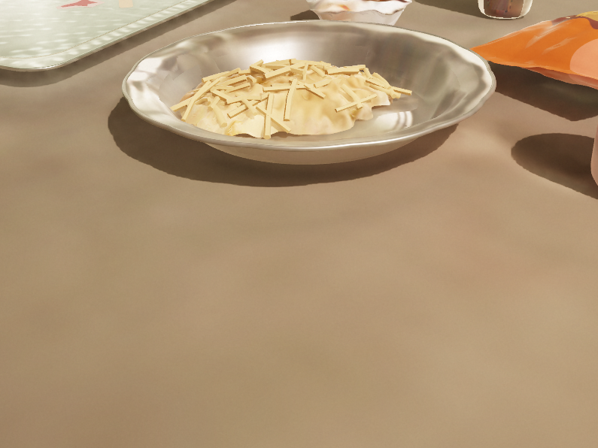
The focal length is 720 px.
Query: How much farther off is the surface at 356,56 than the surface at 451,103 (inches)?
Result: 3.2 inches
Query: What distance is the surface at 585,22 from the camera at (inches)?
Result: 15.2 inches
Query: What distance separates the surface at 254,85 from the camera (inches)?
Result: 14.3 inches
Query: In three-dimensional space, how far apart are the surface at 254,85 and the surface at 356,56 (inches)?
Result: 3.5 inches
